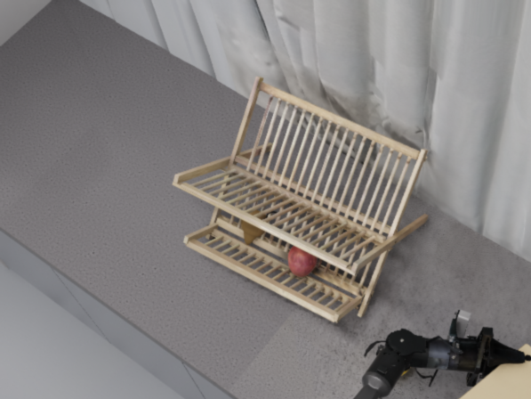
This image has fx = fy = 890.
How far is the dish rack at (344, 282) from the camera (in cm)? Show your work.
Physical size ≈ 39.6 cm
Edges: (257, 282), (342, 117)
Size in the image = sqrt((342 - 257)^2 + (282 - 117)^2) = 186 px
Distance = focal length * physical size / size in the image = 890 * 39.6 / 186 = 189.5 cm
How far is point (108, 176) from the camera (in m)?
2.180
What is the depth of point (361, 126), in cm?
187.0
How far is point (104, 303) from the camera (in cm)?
202.3
